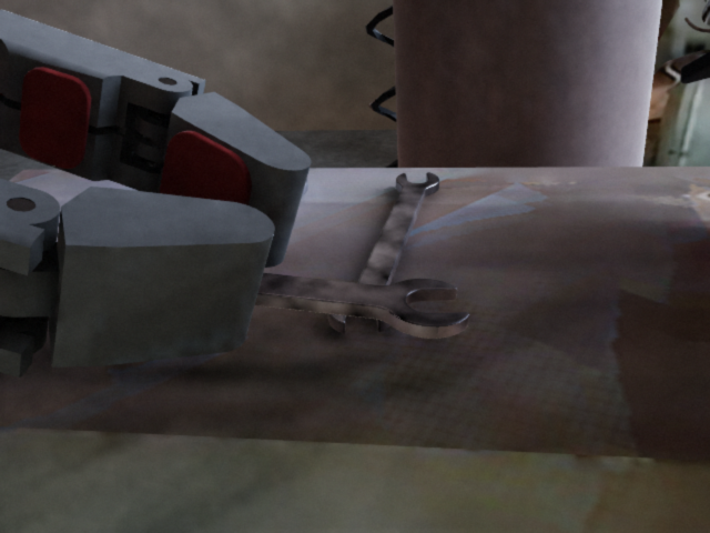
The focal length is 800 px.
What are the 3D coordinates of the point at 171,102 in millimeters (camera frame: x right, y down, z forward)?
(-58, -51, 250)

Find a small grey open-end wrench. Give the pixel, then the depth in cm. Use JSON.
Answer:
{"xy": [385, 258], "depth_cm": 28.1}

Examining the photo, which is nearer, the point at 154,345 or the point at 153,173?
the point at 154,345

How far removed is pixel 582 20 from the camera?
410mm

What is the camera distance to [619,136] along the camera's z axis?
0.45 metres

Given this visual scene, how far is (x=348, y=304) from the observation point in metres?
0.22

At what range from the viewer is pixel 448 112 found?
451 millimetres

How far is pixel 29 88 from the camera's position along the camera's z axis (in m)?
0.24

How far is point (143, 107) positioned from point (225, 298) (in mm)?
87

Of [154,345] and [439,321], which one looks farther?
[439,321]

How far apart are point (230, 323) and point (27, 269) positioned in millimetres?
53

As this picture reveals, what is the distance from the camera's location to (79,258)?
170 mm

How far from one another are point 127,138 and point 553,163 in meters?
0.26

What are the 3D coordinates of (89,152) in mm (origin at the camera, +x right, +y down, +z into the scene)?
(-85, -36, 256)

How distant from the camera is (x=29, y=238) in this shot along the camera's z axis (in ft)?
0.54

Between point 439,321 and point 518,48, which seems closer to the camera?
point 439,321

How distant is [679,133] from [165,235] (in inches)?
76.61

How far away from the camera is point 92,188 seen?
19.0 cm
